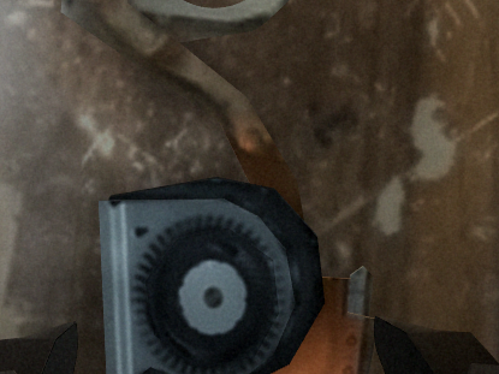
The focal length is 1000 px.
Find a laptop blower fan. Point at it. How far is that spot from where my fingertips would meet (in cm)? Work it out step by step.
Where the fingertips would meet: pixel (224, 329), depth ≈ 22.8 cm
Laptop blower fan: pixel (182, 292), depth ≈ 24.7 cm
Ahead = object depth − fingertip depth = 24.7 − 22.8 = 1.9 cm
Right of the fingertips ≈ -0.9 cm
Down from the fingertips ≈ -0.4 cm
Distance = √(ahead² + right² + down²) = √(1.9² + (-0.9)² + (-0.4)²) = 2.1 cm
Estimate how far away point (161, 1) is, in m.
0.25
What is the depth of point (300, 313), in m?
0.25
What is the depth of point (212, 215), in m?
0.25
